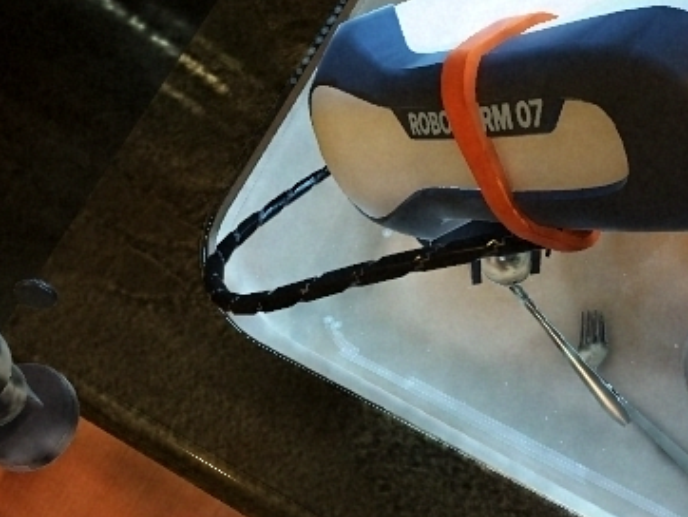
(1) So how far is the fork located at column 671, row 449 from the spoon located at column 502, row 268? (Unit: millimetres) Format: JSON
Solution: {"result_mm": 212}
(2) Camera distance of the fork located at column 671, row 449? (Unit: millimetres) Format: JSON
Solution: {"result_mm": 807}
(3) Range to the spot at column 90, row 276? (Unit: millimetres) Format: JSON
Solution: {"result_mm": 669}
